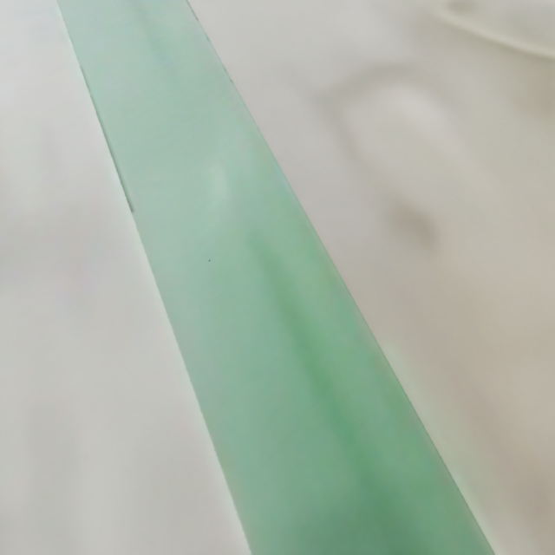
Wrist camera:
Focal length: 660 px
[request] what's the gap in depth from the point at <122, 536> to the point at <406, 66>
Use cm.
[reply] About 10.5cm further away.
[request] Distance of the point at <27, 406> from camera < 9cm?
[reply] nope
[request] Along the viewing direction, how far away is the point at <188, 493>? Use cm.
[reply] About 16.7cm from the camera.
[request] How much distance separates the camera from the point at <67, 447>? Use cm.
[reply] The depth is 17.5cm.
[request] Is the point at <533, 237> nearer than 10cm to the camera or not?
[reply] nope
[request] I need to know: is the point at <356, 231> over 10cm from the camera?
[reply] yep
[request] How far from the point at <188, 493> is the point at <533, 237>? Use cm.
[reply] Approximately 13.4cm.
